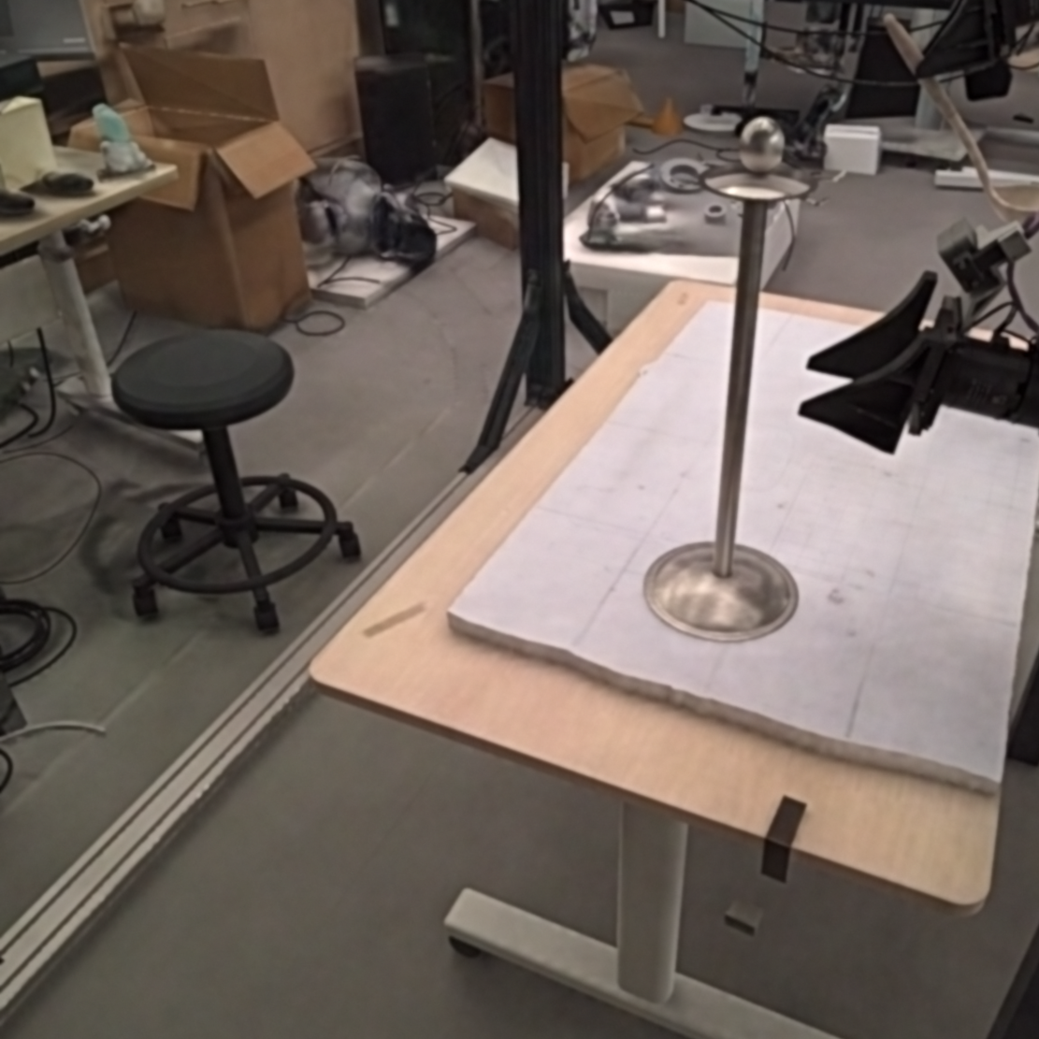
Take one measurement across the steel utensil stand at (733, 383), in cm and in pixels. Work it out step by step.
Real size ≈ 44.7 cm
Opposite edges: (704, 639), (764, 116)
Apparent size = sqrt((764 - 704)^2 + (639 - 116)^2) = 526 px
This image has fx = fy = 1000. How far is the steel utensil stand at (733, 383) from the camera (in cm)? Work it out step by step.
Distance from the camera = focal length * real size / apparent size = 1000 * 44.7 / 526 = 85.0 cm
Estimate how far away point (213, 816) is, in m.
1.522
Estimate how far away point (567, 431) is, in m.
1.240
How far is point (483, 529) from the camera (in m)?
1.074
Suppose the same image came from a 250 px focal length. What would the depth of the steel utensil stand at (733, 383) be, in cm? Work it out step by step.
Distance from the camera = focal length * real size / apparent size = 250 * 44.7 / 526 = 21.2 cm
